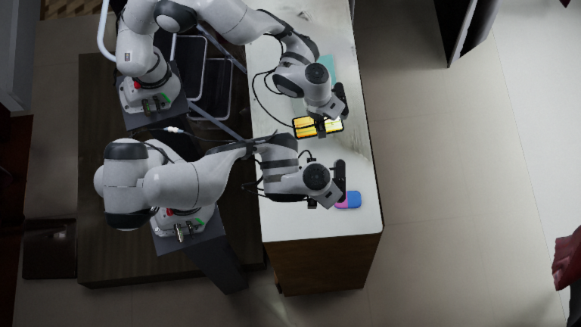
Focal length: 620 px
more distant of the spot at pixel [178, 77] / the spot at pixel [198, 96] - The spot at pixel [198, 96].
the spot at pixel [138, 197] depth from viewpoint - 1.45 m.
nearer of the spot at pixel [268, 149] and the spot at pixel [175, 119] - The spot at pixel [268, 149].
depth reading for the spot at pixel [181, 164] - 1.46 m.
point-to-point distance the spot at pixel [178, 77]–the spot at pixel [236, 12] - 0.68 m.
